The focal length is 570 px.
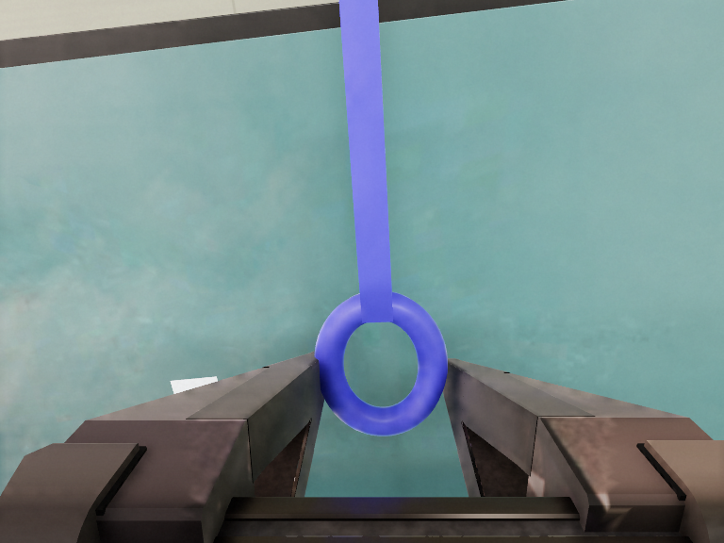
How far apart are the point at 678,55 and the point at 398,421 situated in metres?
0.135

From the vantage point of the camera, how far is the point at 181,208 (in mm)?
192

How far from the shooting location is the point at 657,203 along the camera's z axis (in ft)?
0.602

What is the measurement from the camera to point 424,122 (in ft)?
0.584

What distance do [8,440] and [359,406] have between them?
0.533ft

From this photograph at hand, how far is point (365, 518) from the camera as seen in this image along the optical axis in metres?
0.077

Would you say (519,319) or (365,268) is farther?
(519,319)

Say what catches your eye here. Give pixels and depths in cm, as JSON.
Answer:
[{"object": "blue ring-ended strip", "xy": [426, 394], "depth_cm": 15.2}]

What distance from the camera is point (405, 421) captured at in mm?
155

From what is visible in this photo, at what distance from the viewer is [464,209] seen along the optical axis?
18.7 cm

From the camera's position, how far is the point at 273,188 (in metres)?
0.188

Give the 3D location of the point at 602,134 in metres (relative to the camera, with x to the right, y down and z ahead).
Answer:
(0.075, -0.043, 0.177)

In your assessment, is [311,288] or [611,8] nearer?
[611,8]

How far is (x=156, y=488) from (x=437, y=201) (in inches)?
5.32

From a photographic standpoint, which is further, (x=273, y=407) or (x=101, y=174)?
(x=101, y=174)

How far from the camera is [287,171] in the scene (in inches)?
7.31

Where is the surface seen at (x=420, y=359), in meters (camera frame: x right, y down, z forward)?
(0.015, 0.023, 0.150)

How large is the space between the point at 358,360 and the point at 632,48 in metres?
0.134
